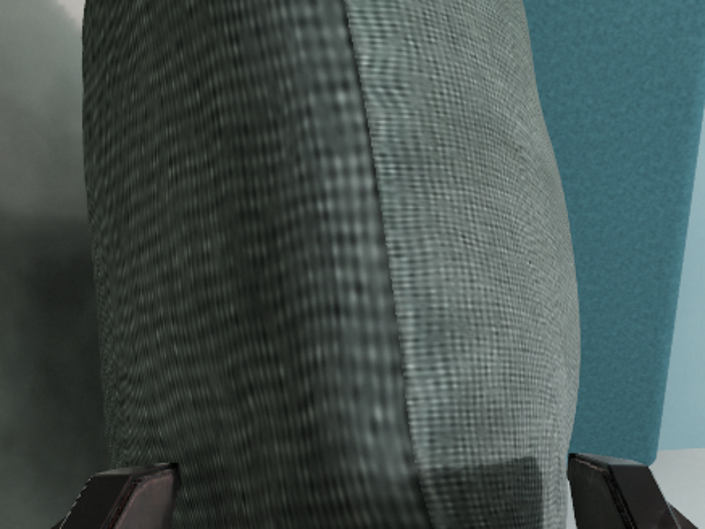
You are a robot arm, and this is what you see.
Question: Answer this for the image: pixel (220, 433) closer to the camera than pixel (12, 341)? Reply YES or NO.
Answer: YES

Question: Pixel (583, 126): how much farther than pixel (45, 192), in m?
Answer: 0.747 m

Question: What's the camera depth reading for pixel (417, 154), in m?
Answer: 0.211 m

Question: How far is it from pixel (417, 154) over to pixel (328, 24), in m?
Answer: 0.037 m

